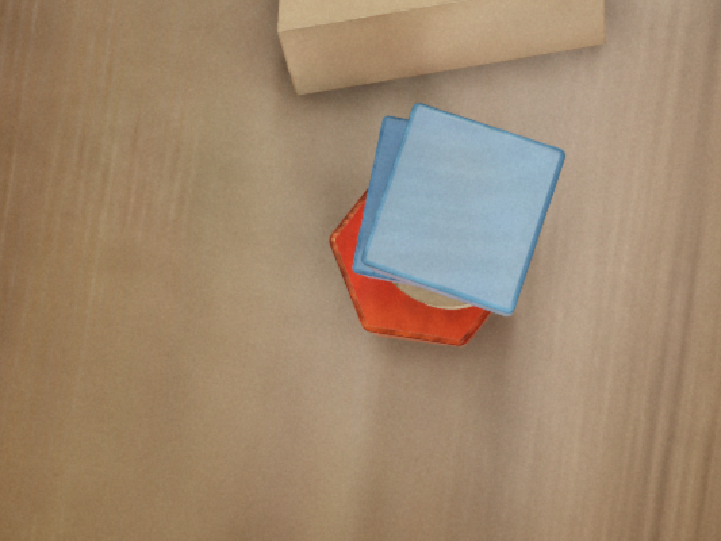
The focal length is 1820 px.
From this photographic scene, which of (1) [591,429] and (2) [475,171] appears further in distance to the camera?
(1) [591,429]

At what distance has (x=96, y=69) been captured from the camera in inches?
17.61

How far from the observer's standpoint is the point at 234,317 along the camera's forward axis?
443mm

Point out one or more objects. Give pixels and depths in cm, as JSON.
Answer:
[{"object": "blue cube", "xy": [428, 215], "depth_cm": 31.0}]

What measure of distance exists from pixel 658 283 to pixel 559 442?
0.147ft

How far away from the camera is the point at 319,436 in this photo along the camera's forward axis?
1.445ft

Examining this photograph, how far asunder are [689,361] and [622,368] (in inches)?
0.62

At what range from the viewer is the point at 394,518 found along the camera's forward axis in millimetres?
438

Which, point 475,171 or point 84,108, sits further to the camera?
point 84,108

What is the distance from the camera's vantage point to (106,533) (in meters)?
0.443

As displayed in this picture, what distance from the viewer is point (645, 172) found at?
437mm

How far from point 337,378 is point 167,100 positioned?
0.080 meters

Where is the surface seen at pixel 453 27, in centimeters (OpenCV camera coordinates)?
(2.2, -5.7, 42.6)

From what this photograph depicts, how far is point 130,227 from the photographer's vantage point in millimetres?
445

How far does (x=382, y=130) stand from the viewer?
34.2cm

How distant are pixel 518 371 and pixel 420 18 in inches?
3.45

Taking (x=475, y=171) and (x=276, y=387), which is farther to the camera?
(x=276, y=387)

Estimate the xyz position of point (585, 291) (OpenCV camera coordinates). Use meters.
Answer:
(0.054, 0.005, 0.437)
